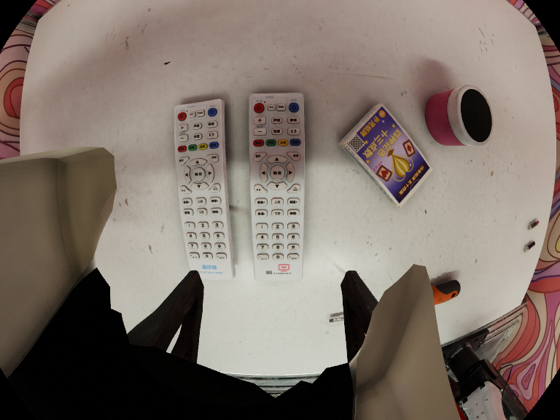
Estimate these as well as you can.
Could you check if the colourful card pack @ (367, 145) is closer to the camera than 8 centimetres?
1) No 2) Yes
1
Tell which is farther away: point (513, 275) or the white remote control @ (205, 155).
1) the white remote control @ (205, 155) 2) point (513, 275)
2
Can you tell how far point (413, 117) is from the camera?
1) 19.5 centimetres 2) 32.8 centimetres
1
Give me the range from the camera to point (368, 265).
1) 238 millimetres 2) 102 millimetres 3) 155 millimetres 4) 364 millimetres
1
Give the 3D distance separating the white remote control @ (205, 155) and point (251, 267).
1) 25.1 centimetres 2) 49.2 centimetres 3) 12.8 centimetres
3
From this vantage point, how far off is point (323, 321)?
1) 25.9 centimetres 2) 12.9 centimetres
1
